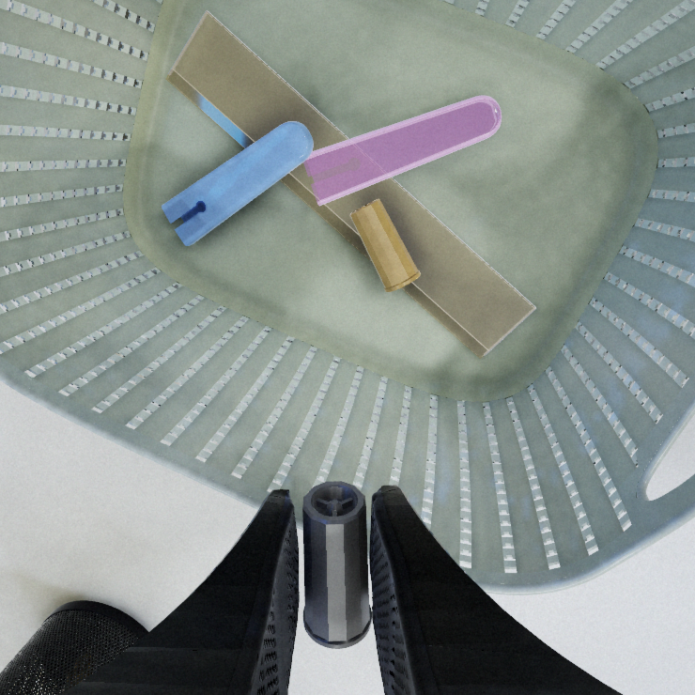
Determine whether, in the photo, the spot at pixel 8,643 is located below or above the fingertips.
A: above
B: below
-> B
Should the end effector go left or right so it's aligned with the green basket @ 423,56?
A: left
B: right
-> B
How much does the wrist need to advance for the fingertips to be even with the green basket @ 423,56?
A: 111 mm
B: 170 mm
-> A
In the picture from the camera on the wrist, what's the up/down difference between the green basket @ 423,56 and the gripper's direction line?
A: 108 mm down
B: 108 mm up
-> B
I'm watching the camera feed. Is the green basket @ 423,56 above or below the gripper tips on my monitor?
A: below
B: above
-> B
